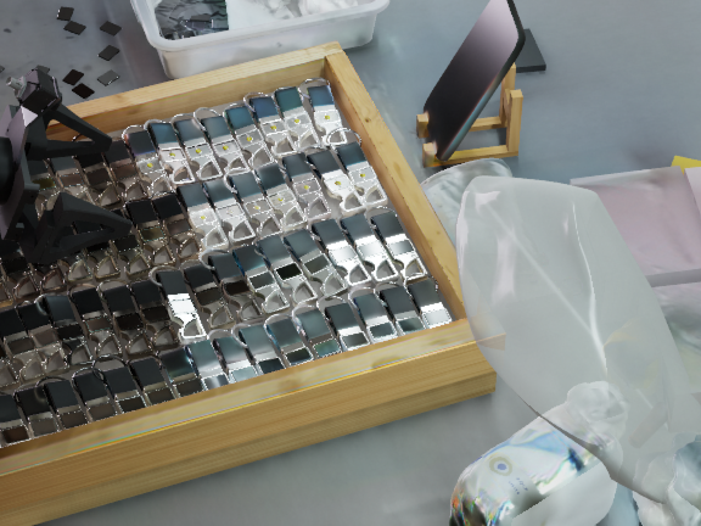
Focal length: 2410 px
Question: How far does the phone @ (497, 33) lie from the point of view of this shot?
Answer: roughly 217 centimetres

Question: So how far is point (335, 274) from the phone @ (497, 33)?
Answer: roughly 28 centimetres

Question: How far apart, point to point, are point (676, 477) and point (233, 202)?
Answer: roughly 47 centimetres

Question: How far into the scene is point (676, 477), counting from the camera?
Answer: roughly 193 centimetres

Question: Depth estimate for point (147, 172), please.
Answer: roughly 215 centimetres

